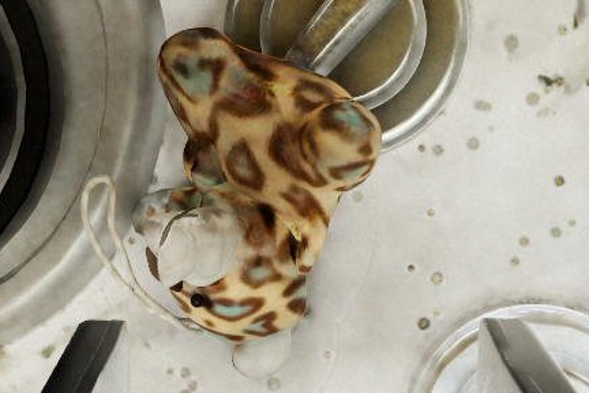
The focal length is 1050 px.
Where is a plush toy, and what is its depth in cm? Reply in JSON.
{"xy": [307, 148], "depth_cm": 19.3}
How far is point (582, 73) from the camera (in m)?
0.222
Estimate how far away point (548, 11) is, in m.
0.223
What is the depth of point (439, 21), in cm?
22.2
